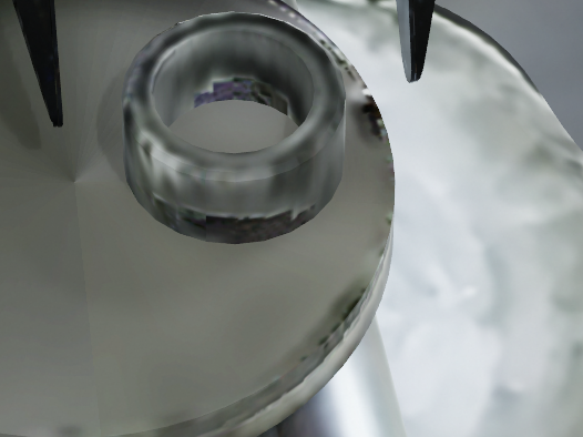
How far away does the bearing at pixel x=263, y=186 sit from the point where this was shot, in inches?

29.6

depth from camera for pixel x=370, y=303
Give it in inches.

30.0

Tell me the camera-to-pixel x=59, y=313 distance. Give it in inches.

29.6

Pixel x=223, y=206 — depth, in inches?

29.7

